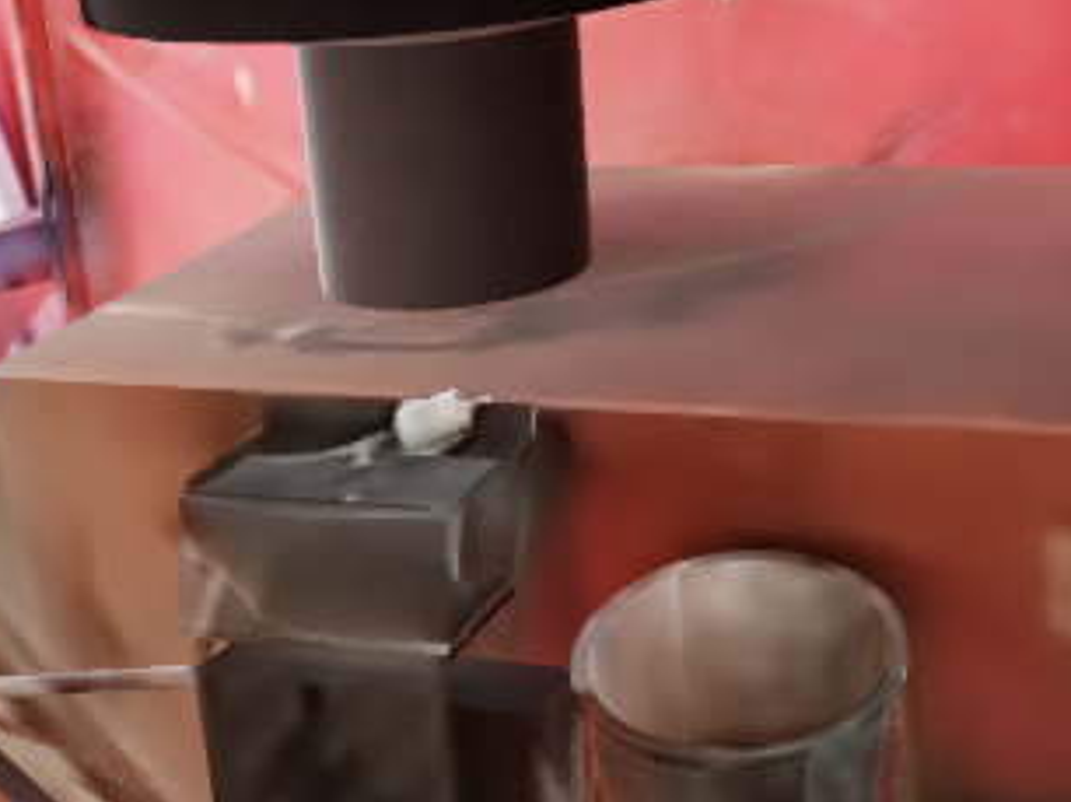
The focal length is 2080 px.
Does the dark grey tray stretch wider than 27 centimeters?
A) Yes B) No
B) No
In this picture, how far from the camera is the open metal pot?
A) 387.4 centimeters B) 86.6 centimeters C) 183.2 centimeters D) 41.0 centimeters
B) 86.6 centimeters
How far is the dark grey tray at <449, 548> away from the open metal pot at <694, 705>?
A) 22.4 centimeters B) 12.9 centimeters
B) 12.9 centimeters
